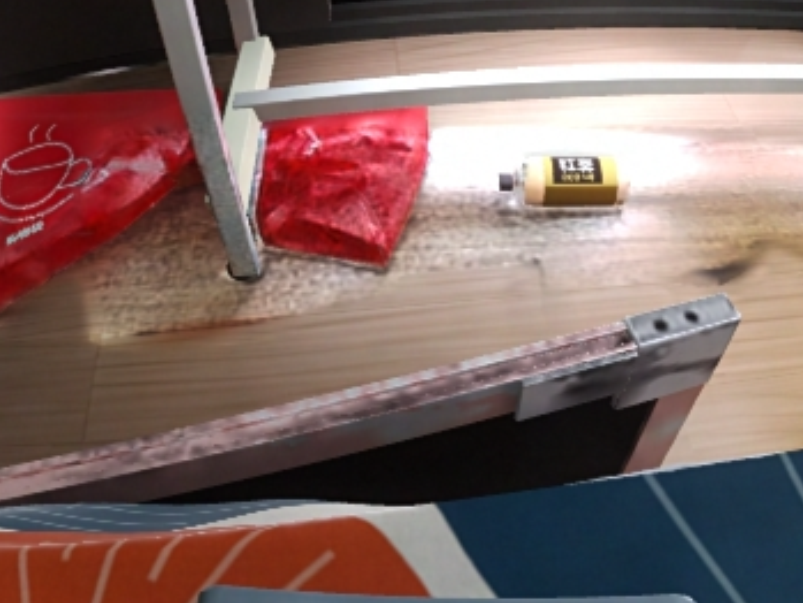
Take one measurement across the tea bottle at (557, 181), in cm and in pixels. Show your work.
Real size ~ 21.4 cm
Opposite edges: (499, 181), (630, 181)
Size in the image = 630 - 499 = 131 px
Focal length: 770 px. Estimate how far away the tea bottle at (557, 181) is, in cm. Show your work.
Distance from the camera = focal length * real size / size in the image = 770 * 21.4 / 131 = 125.8 cm
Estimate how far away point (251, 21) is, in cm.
133.4
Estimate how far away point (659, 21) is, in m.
1.658
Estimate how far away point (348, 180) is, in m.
1.271
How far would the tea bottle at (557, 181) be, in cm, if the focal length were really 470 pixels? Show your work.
Distance from the camera = focal length * real size / size in the image = 470 * 21.4 / 131 = 76.8 cm
